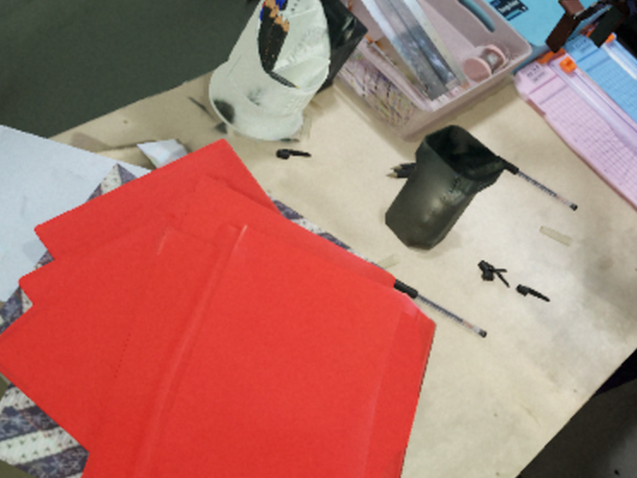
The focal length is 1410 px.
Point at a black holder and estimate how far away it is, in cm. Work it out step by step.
Position in the image: (456, 170)
Endpoints: (393, 232), (477, 140)
Size in pixels = sqrt((477 - 393)^2 + (232 - 140)^2) = 125 px
Physical size: about 15.6 cm
Distance = focal length * physical size / size in pixels = 1410 * 15.6 / 125 = 176.0 cm
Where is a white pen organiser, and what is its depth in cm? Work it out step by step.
Position in the image: (238, 81)
Endpoints: (237, 129), (320, 0)
Size in pixels = sqrt((320 - 237)^2 + (129 - 0)^2) = 153 px
Physical size: about 19.0 cm
Distance = focal length * physical size / size in pixels = 1410 * 19.0 / 153 = 175.1 cm
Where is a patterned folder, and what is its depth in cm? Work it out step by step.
Position in the image: (31, 444)
Endpoints: (25, 471), (51, 419)
Size in pixels = sqrt((51 - 25)^2 + (471 - 419)^2) = 58 px
Physical size: about 5.4 cm
Distance = focal length * physical size / size in pixels = 1410 * 5.4 / 58 = 131.3 cm
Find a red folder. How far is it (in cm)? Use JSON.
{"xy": [136, 388], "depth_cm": 133.2}
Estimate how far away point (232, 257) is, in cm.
145.7
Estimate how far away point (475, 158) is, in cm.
172.8
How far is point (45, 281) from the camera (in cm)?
134.7
